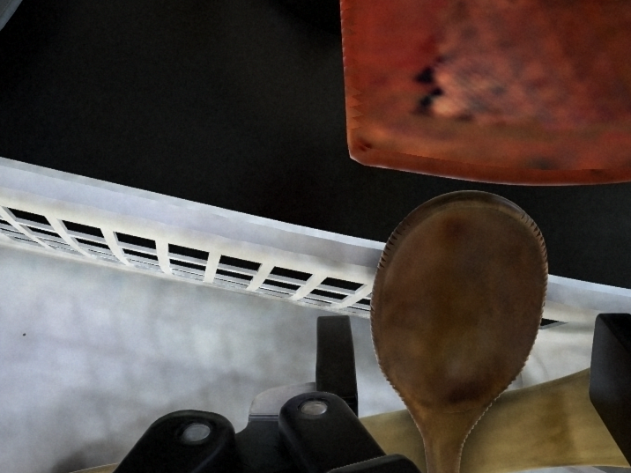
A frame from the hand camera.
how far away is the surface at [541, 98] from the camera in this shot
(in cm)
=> 8.3 cm
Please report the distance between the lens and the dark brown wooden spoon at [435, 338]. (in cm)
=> 18.4 cm
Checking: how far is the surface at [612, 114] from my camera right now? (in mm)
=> 83 mm
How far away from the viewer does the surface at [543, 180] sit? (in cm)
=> 7.8 cm
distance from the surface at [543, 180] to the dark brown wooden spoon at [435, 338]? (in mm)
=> 111 mm
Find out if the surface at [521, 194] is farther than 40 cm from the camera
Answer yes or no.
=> No
